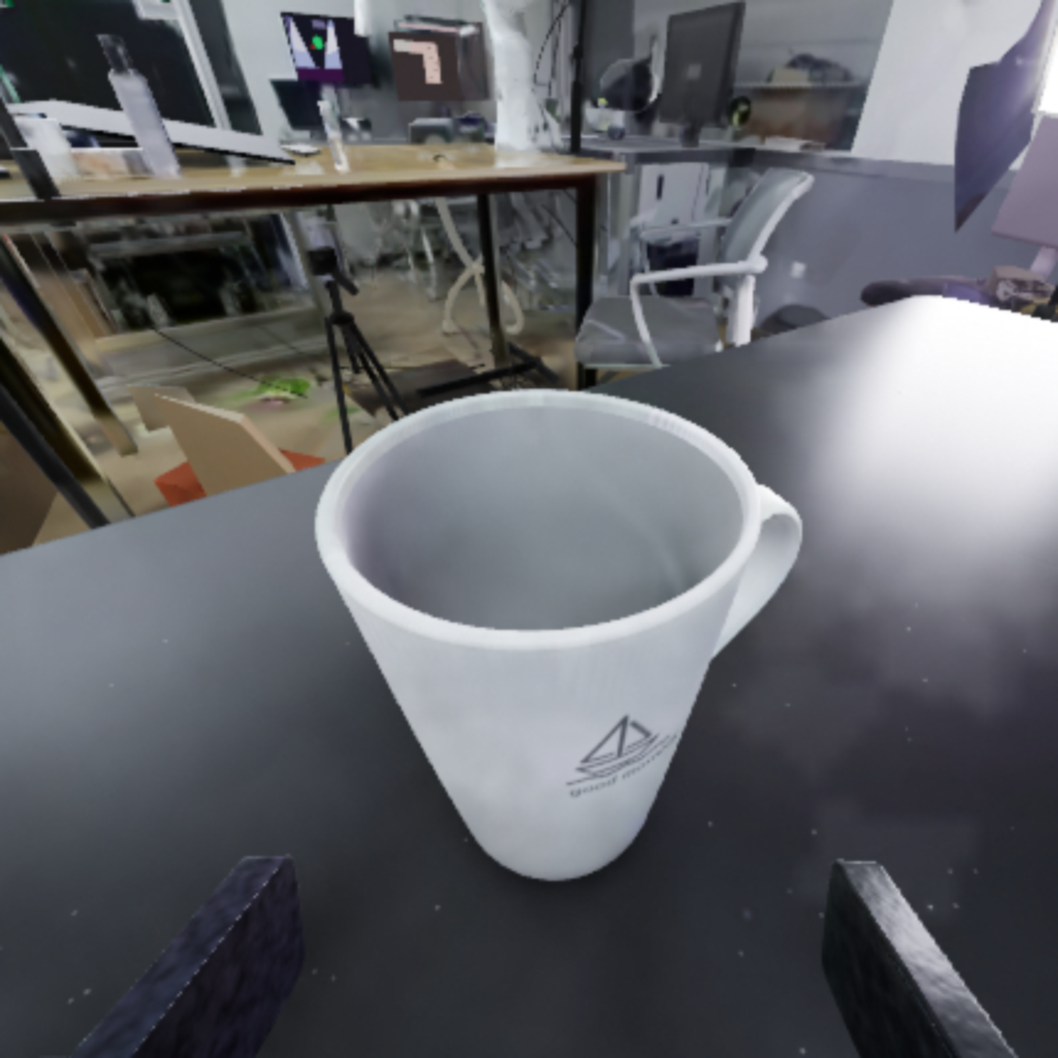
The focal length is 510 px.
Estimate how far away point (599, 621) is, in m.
0.179
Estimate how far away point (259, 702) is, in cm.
20.5
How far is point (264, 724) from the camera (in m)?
0.198
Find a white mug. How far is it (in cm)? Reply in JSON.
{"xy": [513, 621], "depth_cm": 17.7}
